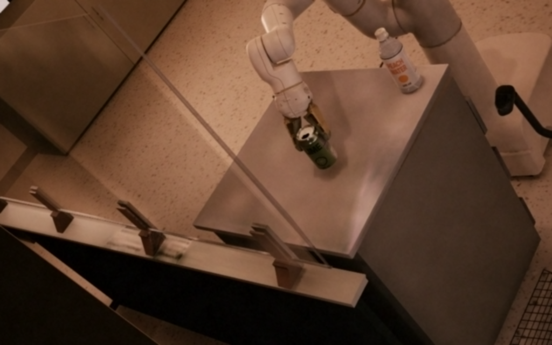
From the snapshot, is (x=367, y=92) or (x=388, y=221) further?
(x=367, y=92)

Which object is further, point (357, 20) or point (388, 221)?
point (357, 20)

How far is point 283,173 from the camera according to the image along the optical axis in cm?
190.6

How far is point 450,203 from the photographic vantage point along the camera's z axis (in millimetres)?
1855

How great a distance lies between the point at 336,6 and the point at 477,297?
0.97 metres

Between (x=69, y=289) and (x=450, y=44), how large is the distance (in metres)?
1.66

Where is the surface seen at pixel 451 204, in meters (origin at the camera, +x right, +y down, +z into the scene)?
(0.483, 0.087, 1.859)

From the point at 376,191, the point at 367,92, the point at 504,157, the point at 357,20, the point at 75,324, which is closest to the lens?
the point at 75,324

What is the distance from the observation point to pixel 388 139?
5.743 ft

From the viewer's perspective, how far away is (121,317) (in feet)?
3.21

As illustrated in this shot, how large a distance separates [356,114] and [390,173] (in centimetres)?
29.1

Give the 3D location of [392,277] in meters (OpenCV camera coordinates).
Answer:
(0.295, 0.267, 1.708)

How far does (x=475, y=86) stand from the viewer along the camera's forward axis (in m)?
2.33

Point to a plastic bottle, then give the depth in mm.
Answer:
(402,70), 1768 mm

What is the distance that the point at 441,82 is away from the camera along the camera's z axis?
5.895ft

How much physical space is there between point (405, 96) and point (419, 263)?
1.468ft

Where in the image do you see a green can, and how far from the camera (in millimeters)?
[322, 161], 1741 millimeters

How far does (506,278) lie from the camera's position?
2.12 metres

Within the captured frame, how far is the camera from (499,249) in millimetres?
2066
